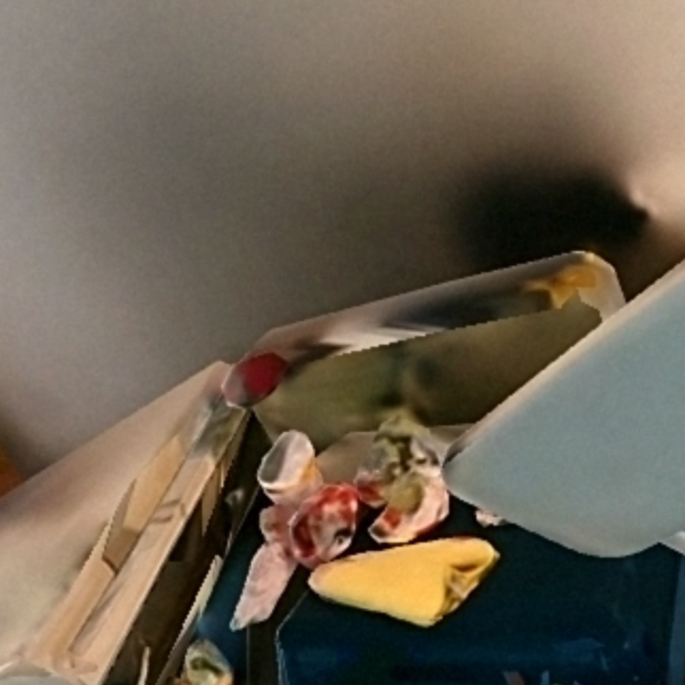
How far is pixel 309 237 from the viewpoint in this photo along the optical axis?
190.5 centimetres

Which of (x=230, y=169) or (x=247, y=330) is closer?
(x=230, y=169)

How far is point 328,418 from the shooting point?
1.829 metres

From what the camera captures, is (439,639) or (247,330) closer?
(439,639)

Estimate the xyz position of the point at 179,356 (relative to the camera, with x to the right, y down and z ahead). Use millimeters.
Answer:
(-436, 42, 2253)

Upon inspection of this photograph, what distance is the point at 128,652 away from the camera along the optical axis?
1592mm

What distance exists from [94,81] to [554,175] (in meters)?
1.065

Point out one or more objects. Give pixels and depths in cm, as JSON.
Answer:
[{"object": "yellow wedge", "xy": [403, 581], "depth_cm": 122.1}]

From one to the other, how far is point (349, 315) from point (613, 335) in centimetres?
133.3

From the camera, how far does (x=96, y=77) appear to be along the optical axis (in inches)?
75.31

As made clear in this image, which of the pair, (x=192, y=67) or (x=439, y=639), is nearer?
(x=439, y=639)

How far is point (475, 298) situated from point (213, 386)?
69.6 cm

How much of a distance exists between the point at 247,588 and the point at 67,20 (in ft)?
4.230

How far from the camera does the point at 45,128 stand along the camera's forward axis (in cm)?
204.0

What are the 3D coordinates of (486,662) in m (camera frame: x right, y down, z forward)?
(0.206, 0.460, 1.109)

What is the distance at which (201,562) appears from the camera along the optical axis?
5.823ft

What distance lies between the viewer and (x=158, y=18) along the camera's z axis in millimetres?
1780

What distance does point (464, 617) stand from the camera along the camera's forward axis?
3.700 ft
